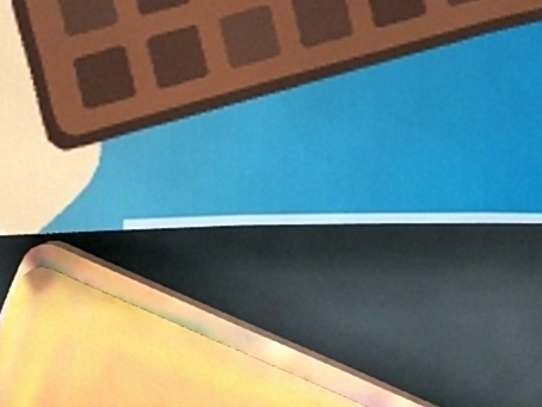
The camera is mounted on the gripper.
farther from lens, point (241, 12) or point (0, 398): point (0, 398)
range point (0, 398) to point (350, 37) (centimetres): 11
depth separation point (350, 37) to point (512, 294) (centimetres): 9
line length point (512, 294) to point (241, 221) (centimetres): 10
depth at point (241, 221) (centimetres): 8
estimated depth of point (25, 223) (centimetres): 8
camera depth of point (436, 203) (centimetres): 8
